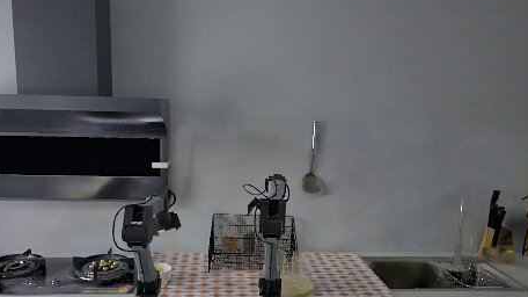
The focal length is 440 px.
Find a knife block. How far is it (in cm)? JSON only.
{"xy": [493, 240], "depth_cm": 234.5}
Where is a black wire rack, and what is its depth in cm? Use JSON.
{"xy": [211, 258], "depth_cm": 207.4}
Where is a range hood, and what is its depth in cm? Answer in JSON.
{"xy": [49, 147], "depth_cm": 211.8}
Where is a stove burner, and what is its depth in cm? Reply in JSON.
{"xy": [28, 256], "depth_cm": 212.4}
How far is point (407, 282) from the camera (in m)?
2.356
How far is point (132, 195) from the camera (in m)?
2.237
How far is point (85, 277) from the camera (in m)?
1.943
